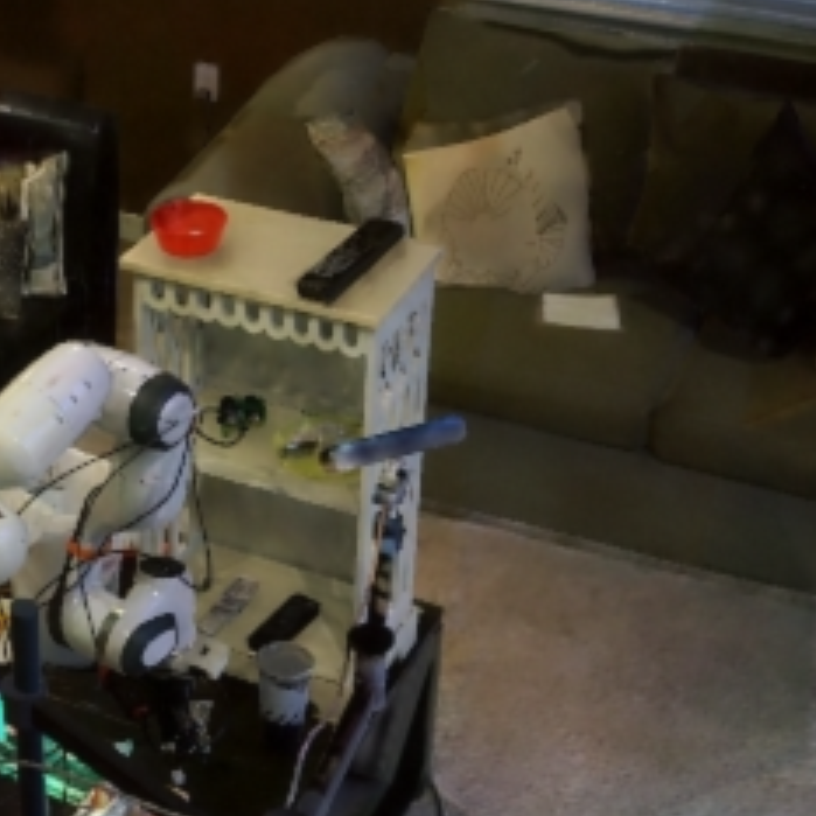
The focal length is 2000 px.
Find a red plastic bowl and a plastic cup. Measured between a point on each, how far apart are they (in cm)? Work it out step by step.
Red plastic bowl: pixel (190, 211), depth ≈ 303.7 cm
Plastic cup: pixel (285, 716), depth ≈ 307.5 cm
Gap in the image plane ≈ 78.6 cm
Depth gap = 307.5 − 303.7 = 3.8 cm
Total distance = √(gap in the image plane² + depth gap²) = √(78.6² + 3.8²) = 78.7 cm
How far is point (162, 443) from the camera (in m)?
2.58
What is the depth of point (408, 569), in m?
3.26
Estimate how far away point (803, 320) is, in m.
4.17
